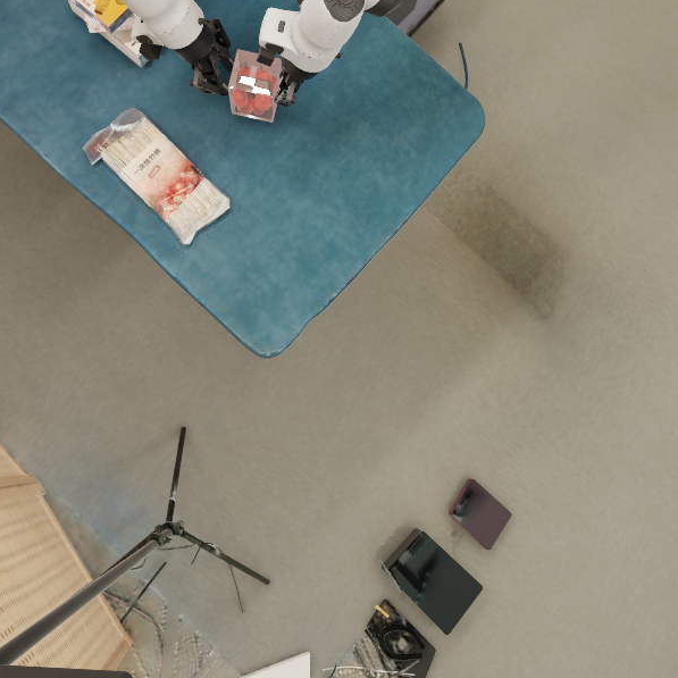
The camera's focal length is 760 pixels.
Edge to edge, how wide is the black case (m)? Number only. 0.16
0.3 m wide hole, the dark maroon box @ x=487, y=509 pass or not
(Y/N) Y
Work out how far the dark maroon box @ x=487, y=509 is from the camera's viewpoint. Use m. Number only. 2.16
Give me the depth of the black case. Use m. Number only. 2.05
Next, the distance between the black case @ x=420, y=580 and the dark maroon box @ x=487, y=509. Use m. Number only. 0.28
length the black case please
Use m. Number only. 0.24
